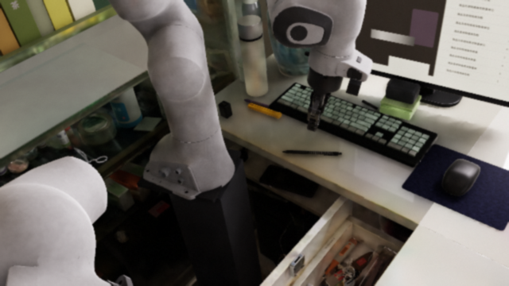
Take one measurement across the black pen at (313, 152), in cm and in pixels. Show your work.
Actual size ≈ 14.4 cm
Edge pixels: (282, 151), (341, 154)
Size in the image = √((341 − 282)² + (154 − 151)²) = 59 px
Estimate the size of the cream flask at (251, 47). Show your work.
Actual size ≈ 23.4 cm
Edge pixels: (248, 15), (256, 96)
Size in the image = √((256 − 248)² + (96 − 15)²) = 81 px
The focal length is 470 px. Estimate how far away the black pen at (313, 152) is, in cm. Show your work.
Distance from the camera = focal length × actual size ÷ size in the image = 470 × 14.4 ÷ 59 = 114.7 cm
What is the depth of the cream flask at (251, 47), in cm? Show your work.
Distance from the camera = focal length × actual size ÷ size in the image = 470 × 23.4 ÷ 81 = 135.8 cm
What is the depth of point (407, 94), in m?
1.181
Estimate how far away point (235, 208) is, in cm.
116.7
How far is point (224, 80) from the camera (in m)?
1.560
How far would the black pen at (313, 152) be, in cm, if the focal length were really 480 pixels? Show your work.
Distance from the camera = focal length × actual size ÷ size in the image = 480 × 14.4 ÷ 59 = 117.2 cm
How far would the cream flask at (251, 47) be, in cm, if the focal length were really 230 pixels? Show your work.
Distance from the camera = focal length × actual size ÷ size in the image = 230 × 23.4 ÷ 81 = 66.4 cm
